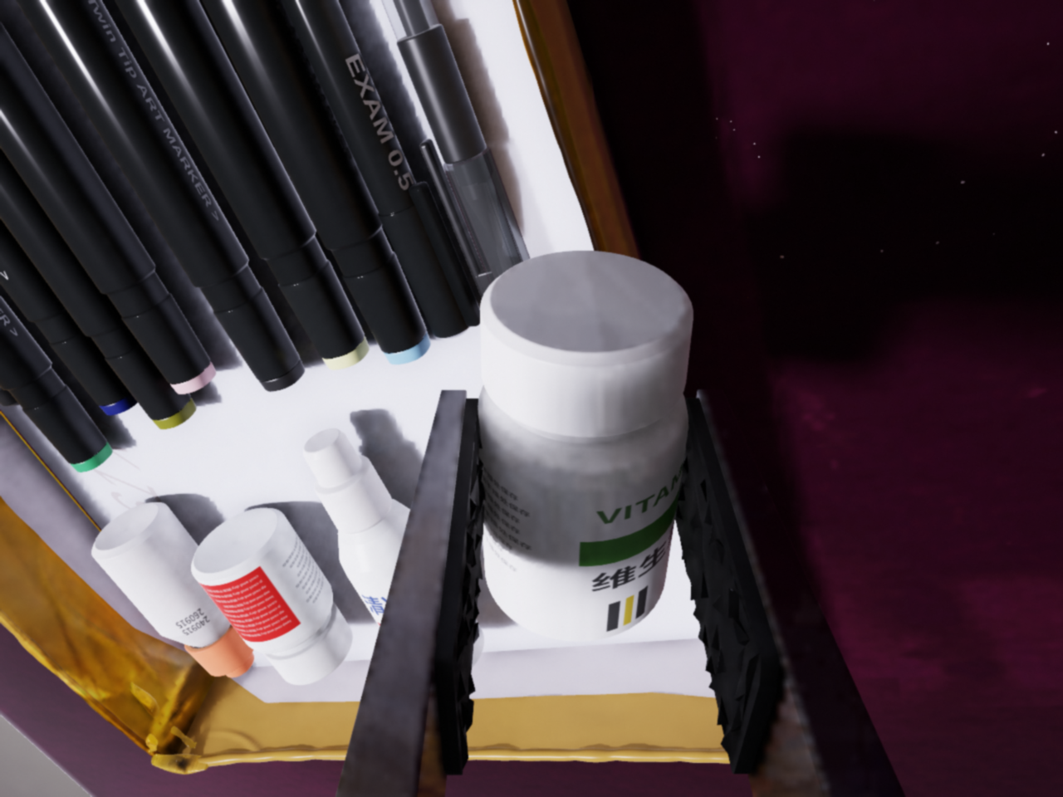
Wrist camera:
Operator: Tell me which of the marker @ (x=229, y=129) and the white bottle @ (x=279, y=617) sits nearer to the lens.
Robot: The marker
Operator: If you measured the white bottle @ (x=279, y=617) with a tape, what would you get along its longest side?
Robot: 51 millimeters
